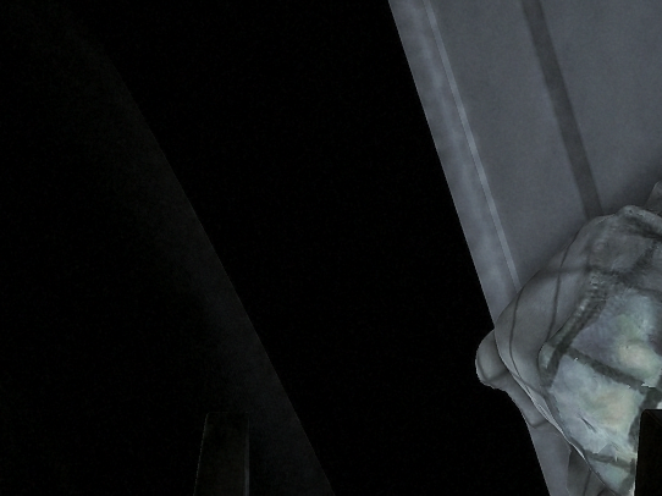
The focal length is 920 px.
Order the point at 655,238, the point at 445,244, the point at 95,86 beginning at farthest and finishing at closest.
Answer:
the point at 445,244 → the point at 95,86 → the point at 655,238

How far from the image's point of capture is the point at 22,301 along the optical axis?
1.056 ft

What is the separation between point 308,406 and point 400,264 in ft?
0.377

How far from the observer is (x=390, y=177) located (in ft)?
1.887

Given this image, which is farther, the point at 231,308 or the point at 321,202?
the point at 321,202

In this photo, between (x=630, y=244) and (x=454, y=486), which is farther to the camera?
(x=454, y=486)

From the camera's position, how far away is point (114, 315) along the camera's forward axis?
0.348 metres

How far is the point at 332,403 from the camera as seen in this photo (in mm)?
614

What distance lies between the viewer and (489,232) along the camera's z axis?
44.4 cm

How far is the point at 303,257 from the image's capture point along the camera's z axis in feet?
1.942

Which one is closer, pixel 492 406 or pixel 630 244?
pixel 630 244

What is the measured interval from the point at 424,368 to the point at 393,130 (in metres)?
0.156

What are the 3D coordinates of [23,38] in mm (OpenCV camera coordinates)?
(-138, -94, 408)

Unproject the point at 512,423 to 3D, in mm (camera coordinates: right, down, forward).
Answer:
(117, 113, 605)

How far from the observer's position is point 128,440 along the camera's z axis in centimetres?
34.0

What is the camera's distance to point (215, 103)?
0.574m

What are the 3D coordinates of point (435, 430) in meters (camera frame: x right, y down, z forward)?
(0.068, 0.120, 0.611)

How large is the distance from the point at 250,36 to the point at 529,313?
257 millimetres

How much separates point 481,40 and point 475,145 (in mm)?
48

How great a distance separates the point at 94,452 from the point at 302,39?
0.313 meters

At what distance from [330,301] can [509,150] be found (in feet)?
0.659

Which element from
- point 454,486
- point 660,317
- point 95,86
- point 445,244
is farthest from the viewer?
point 454,486

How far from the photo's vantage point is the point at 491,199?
17.30 inches
